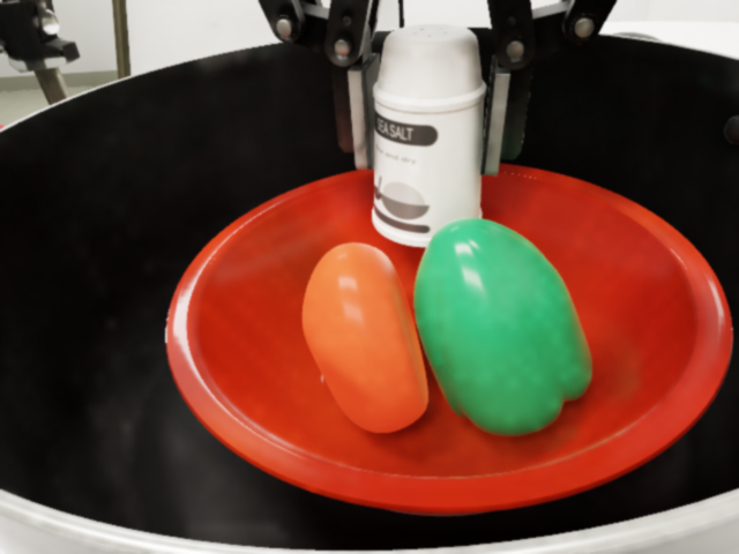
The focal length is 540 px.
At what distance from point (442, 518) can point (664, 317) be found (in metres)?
0.09

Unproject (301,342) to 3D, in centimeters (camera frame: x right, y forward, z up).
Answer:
(-2.6, 20.8, -2.5)

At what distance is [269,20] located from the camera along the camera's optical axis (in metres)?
0.17

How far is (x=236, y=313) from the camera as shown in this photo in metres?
0.19

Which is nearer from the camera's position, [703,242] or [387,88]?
[387,88]

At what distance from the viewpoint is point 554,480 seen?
0.348ft

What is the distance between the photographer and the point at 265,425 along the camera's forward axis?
14.7 cm

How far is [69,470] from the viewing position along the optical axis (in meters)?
0.17

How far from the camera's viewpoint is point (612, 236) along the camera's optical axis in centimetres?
19.1

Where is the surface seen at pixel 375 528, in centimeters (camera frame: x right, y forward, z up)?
(0.2, 16.1, -7.5)

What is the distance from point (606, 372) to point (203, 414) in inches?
4.86

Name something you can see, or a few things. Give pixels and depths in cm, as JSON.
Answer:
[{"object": "white small bottle", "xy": [447, 187], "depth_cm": 18.5}]

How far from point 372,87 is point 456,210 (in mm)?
52

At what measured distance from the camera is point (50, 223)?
187mm

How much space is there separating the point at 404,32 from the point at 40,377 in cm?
16.3

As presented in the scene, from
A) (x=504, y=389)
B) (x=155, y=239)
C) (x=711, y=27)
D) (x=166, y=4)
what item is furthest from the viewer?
(x=166, y=4)

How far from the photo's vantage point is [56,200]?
0.620ft

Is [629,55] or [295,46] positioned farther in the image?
[295,46]
